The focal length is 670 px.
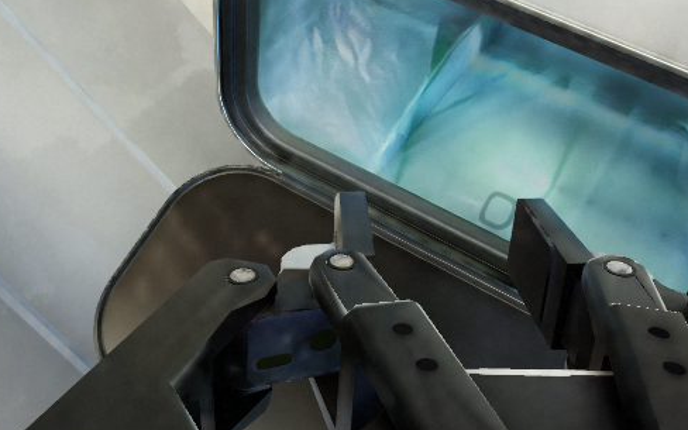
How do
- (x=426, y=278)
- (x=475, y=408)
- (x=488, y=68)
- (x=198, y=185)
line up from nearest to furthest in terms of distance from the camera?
1. (x=475, y=408)
2. (x=426, y=278)
3. (x=198, y=185)
4. (x=488, y=68)

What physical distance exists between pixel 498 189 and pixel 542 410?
0.701 feet

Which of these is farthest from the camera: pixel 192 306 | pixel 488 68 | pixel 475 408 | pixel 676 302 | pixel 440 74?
pixel 488 68

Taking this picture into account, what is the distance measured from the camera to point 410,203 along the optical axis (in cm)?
28.7

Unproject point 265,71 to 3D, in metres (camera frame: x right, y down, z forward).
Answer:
(-0.036, -0.066, 0.306)

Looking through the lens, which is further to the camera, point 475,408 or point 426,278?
point 426,278

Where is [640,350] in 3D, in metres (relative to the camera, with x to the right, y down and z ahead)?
(0.042, 0.019, 0.095)

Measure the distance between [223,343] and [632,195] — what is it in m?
0.250

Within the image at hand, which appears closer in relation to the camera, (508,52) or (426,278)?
(426,278)

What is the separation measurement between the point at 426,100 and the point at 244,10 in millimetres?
103

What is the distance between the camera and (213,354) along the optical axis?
104 mm

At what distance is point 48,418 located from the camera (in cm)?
8.3

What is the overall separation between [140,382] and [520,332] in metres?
0.205

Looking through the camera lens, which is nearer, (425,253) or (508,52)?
(425,253)

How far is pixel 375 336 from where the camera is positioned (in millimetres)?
95

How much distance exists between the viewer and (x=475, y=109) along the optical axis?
0.329 meters

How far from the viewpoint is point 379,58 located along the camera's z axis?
12.98 inches

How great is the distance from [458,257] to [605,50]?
0.114 m

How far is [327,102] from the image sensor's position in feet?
1.045

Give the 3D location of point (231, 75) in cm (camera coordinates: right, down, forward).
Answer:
(-4.8, -5.9, 28.4)

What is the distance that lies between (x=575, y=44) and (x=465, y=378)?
145 mm

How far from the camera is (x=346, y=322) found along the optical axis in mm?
105

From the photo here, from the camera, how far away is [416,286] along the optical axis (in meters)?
0.278
